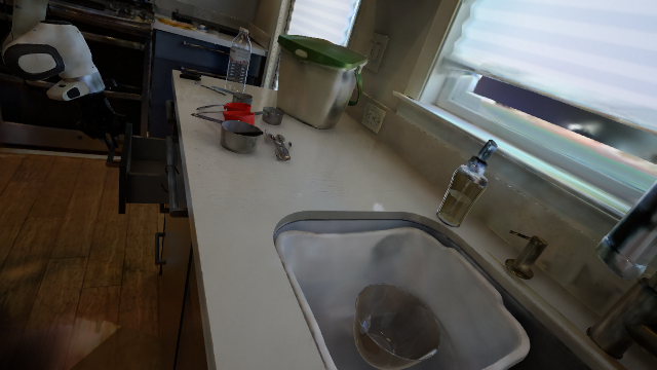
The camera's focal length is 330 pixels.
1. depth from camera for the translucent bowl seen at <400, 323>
0.665 m
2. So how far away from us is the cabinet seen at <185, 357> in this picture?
0.606 m
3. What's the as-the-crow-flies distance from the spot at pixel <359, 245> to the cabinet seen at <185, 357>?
0.387 m
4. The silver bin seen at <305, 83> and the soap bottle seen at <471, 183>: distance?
0.556 m
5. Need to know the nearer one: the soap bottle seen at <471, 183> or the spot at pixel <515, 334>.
the spot at pixel <515, 334>
